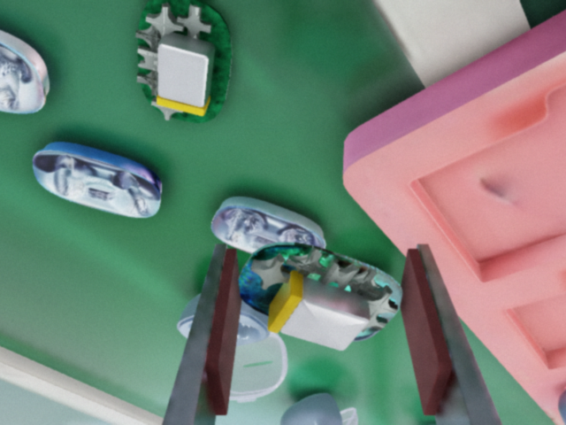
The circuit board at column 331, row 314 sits 13.8cm from the camera.
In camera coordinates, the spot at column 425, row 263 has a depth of 13.3cm.
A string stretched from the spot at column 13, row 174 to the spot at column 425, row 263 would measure 21.5cm.
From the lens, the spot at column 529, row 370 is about 26.7cm away.
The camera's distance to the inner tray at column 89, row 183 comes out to 22.6cm.
